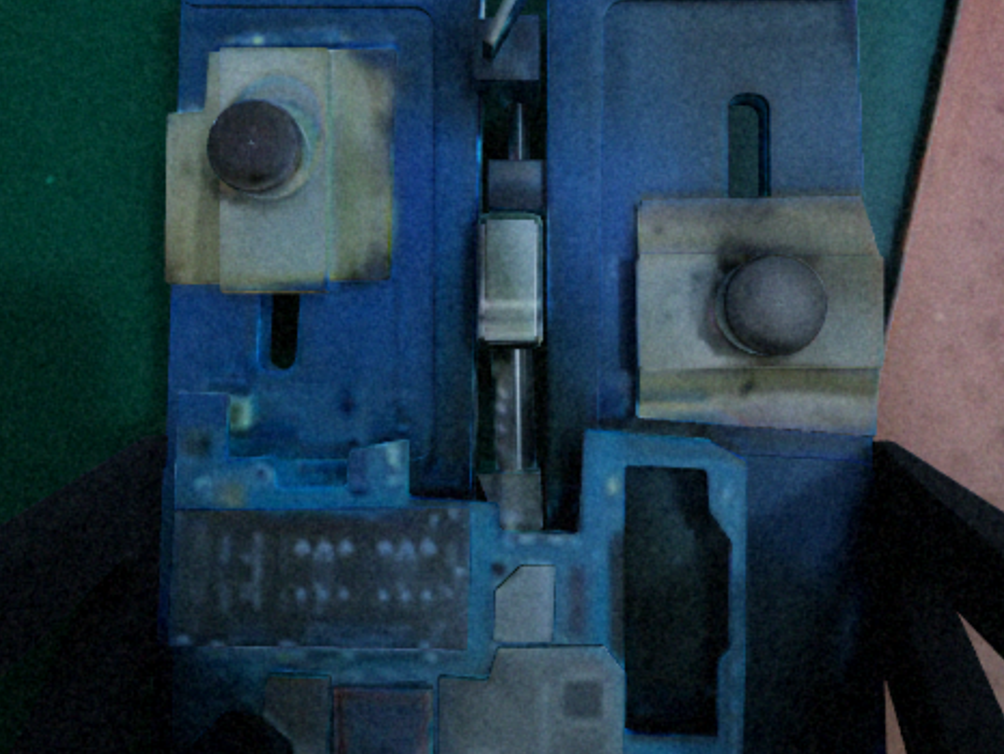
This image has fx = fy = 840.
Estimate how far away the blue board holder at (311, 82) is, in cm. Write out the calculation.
True size ≈ 8.9 cm
Opposite edges: (168, 354), (883, 354)
Size in pixels = 883 - 168 = 715 px
Depth = focal length × true size / size in pixels = 840 × 8.9 / 715 = 10.5 cm
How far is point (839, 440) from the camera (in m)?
0.104
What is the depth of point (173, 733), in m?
0.098
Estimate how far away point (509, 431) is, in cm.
9.9
